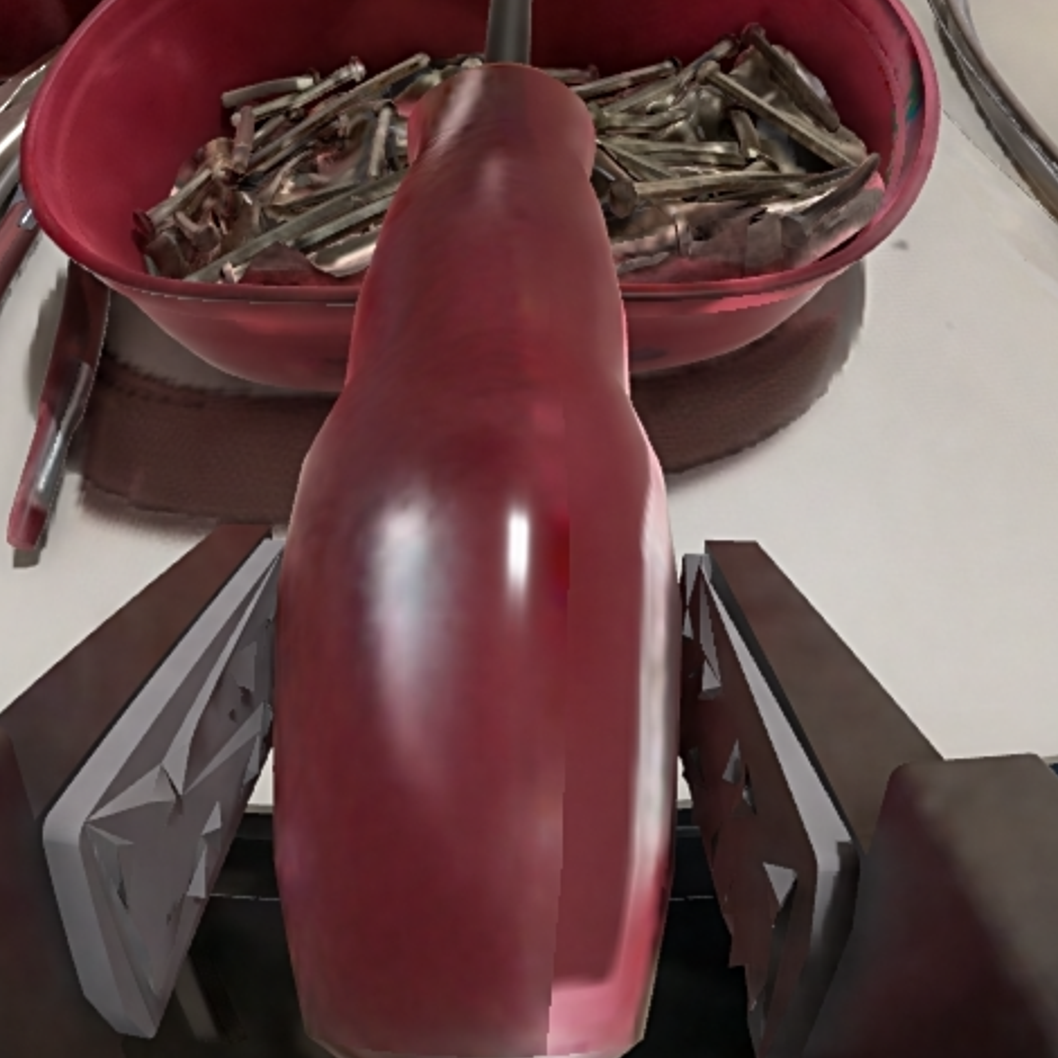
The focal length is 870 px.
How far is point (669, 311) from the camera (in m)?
0.16
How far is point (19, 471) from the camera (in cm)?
18.4
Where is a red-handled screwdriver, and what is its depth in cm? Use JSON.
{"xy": [444, 444], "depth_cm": 5.7}
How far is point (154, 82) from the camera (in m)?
0.19
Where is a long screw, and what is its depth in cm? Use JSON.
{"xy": [388, 77], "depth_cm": 22.4}
